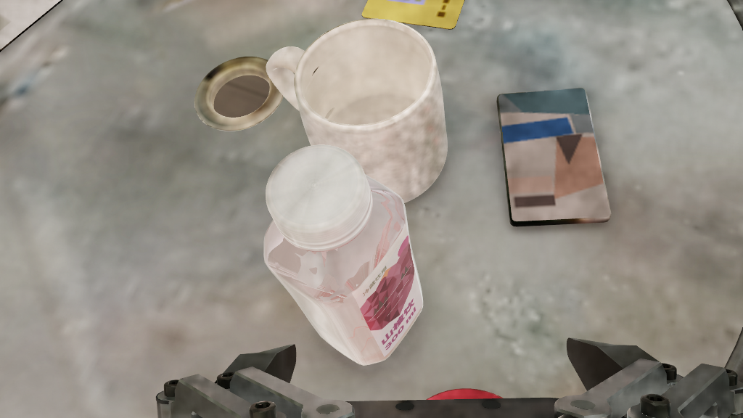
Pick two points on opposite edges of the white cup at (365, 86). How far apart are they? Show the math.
Real size ≈ 12.0 cm
Endpoints: (330, 29), (427, 188)
Apparent size = √((427 - 330)² + (188 - 29)²) = 186 px
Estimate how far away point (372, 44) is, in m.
0.387
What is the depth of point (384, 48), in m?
0.390
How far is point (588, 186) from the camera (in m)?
0.387
